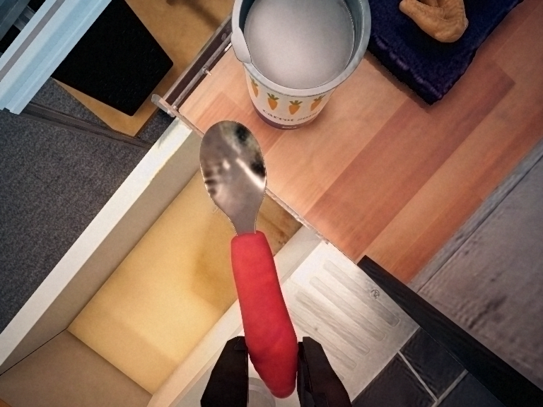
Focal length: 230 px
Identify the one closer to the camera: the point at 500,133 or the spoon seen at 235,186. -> spoon seen at 235,186
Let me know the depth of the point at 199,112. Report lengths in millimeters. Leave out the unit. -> 185
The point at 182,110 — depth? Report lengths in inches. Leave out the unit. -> 7.3
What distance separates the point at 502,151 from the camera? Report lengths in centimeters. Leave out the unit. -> 19.1
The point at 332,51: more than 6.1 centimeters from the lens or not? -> Yes.
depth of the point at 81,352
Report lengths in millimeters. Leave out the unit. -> 293
